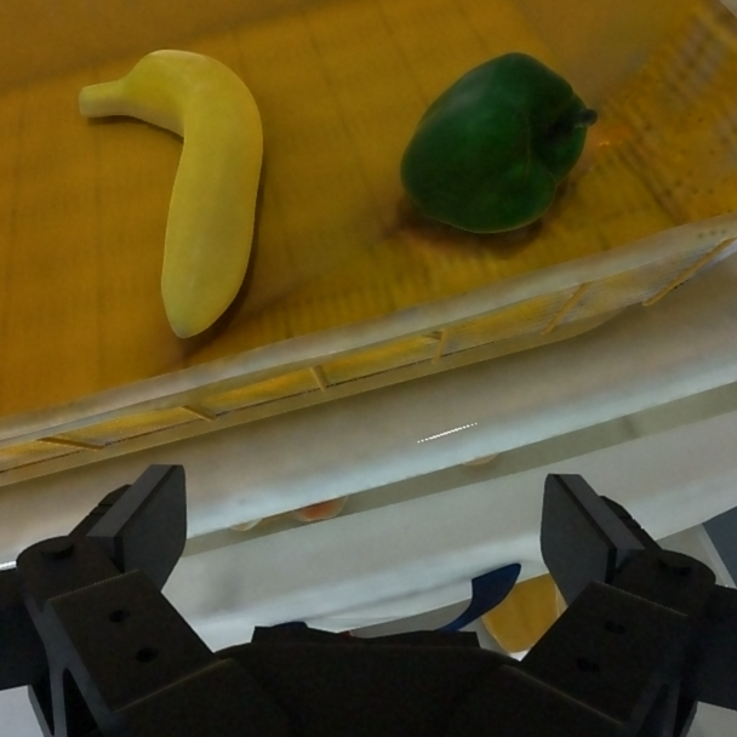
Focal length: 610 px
**Question:** How far from the yellow banana at (199,291) is the green bell pepper at (485,142)?
**Answer:** 4.8 in.

**Question:** Judging by the image, how wide do you think the green bell pepper at (485,142) is?
**Answer:** 2.4 in.

**Question:** How far does the yellow banana at (199,291) lie from the point of view of this shot?
**Answer:** 9.4 in.

